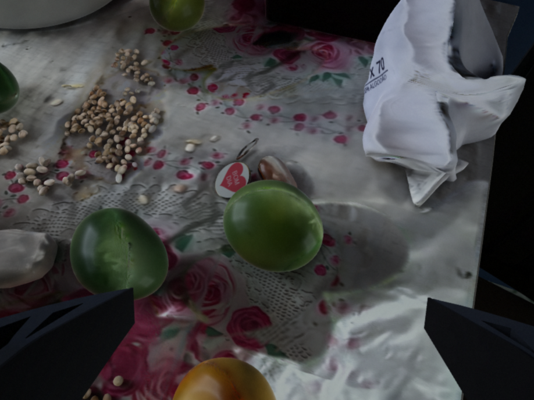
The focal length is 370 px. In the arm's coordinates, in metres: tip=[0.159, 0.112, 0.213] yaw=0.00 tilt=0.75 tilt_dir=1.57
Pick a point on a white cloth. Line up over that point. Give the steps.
White cloth: at (463, 91)
Going straight down, the gripper lands at: (269, 380)
Gap right in the picture: about 0.183 m
Gap up in the picture: about 0.259 m
Picture right, in the arm's axes = (cos(yaw), sin(yaw)) = (cos(0.00), sin(0.00)) = (1.000, 0.000)
Picture up, in the arm's axes = (-sin(yaw), cos(yaw)) = (0.000, 1.000)
Move = gap right * picture right + gap up * picture up = 0.183 * (1.000, 0.000) + 0.259 * (0.000, 1.000) = (0.183, 0.259) m
Goal = tip + move = (0.159, 0.112) + (0.183, 0.259) = (0.342, 0.371) m
Distance to move = sqrt(0.183^2 + 0.259^2) = 0.317 m
Already lined up (within 0.02 m)? 0.317 >= 0.02, so no
